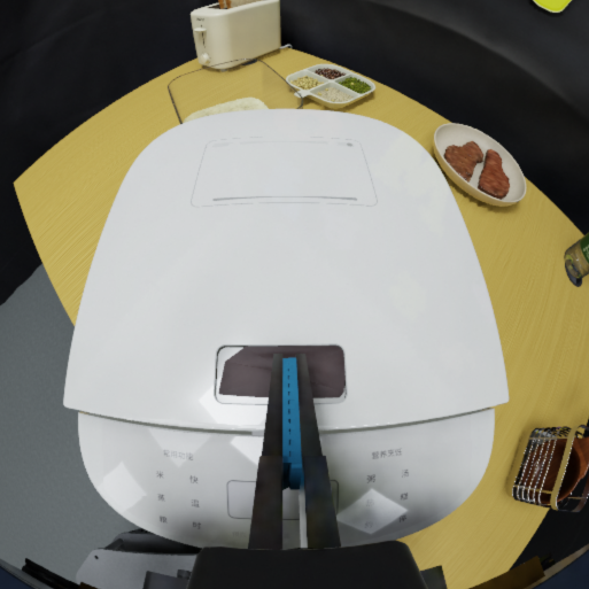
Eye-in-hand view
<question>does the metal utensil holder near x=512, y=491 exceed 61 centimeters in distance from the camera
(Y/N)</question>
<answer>N.</answer>
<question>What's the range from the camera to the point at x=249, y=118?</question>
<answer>~20.5 centimeters.</answer>
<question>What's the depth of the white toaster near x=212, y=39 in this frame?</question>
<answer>~48.1 centimeters.</answer>
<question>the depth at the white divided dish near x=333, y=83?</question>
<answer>~52.1 centimeters.</answer>
